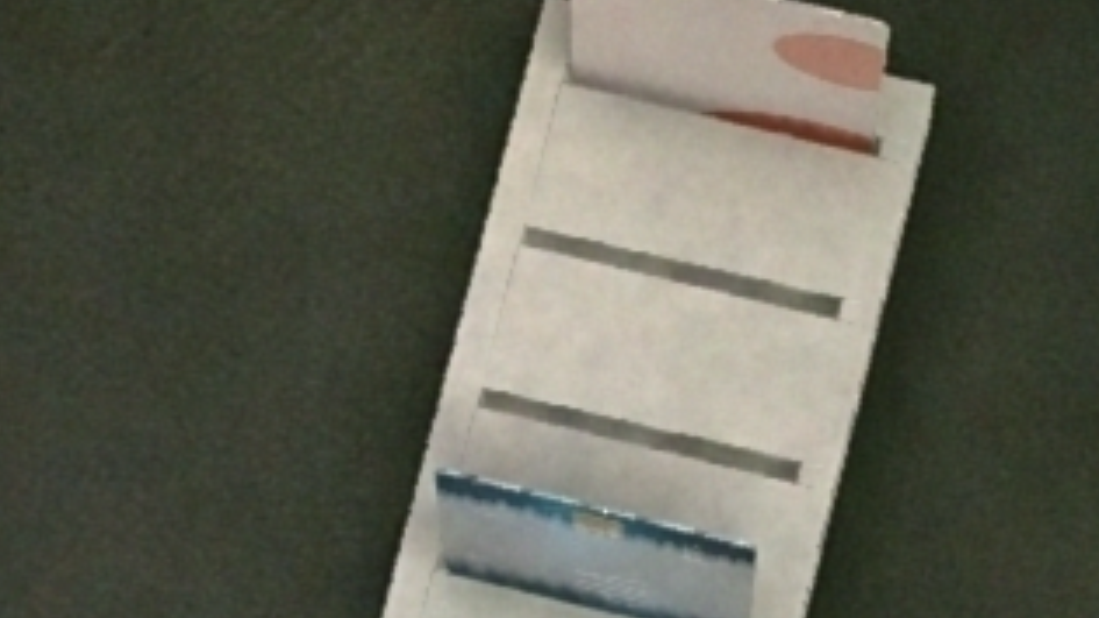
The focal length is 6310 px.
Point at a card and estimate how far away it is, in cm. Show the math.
Pixel: (535, 535)
Edges: (439, 517), (753, 594)
Apparent span = √((753 - 439)² + (594 - 517)²) = 323 px
Physical span ≈ 5.4 cm
Distance from the camera = focal length × physical span / apparent span = 6310 × 5.4 / 323 = 105.5 cm
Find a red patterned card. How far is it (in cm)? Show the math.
Pixel: (755, 33)
Edges: (572, 15), (882, 88)
Apparent span = √((882 - 572)² + (88 - 15)²) = 318 px
Physical span ≈ 5.4 cm
Distance from the camera = focal length × physical span / apparent span = 6310 × 5.4 / 318 = 107.2 cm
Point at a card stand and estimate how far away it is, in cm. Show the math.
Pixel: (699, 295)
Edges: (460, 318), (854, 417)
Apparent span = √((854 - 460)² + (417 - 318)²) = 406 px
Physical span ≈ 7.0 cm
Distance from the camera = focal length × physical span / apparent span = 6310 × 7.0 / 406 = 108.8 cm
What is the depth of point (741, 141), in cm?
110.1
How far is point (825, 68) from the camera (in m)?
1.06
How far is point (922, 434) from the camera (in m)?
1.11
